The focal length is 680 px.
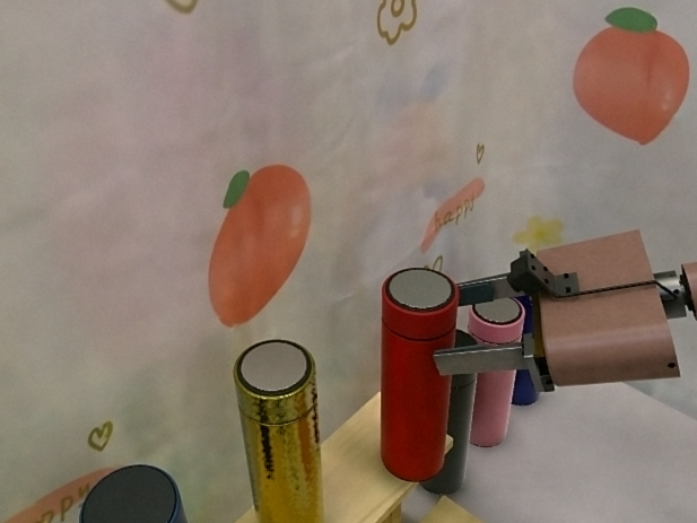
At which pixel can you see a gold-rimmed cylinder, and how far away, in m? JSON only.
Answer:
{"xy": [269, 395], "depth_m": 0.505}

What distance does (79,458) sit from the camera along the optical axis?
20.93 inches

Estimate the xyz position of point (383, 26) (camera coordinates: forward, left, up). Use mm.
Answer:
(632, -32, 219)

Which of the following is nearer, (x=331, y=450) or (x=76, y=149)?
(x=76, y=149)

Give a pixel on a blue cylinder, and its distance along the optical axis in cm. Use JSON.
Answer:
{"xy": [147, 514], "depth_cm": 42.3}

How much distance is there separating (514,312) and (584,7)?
0.373m

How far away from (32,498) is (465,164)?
595 millimetres

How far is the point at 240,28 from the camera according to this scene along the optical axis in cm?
50.4

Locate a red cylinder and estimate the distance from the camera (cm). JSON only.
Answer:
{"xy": [420, 310], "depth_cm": 57.1}

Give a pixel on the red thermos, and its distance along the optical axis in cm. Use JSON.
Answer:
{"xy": [402, 404], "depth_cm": 63.8}

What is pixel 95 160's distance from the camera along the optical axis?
1.415 ft

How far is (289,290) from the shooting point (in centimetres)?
70.1

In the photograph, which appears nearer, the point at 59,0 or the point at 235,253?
the point at 59,0

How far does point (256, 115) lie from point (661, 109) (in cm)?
53.1

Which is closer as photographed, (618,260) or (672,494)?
(618,260)

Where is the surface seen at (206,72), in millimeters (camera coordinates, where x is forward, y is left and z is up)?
(473, 102, 135)

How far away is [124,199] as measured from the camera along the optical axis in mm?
463

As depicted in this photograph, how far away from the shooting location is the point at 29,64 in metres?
0.370

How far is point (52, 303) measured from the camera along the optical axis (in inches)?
17.74

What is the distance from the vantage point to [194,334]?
22.71 inches

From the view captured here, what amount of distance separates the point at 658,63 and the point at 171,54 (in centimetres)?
61.8
